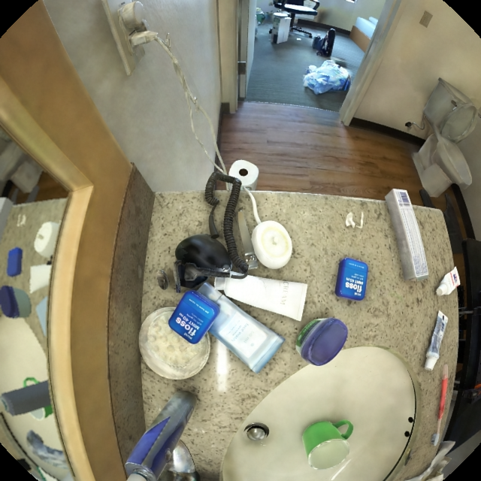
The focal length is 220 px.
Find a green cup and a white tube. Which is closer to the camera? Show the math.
Green cup: pixel (331, 442), depth ≈ 27.1 cm
White tube: pixel (252, 287), depth ≈ 23.4 cm
Comparison: 23.4 < 27.1
Closer to the camera: white tube
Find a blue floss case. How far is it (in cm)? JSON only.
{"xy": [191, 316], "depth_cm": 21.5}
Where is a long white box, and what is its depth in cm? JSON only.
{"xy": [411, 265], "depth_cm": 24.7}
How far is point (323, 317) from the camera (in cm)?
25.1
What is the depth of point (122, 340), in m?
0.192
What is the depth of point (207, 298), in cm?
22.7
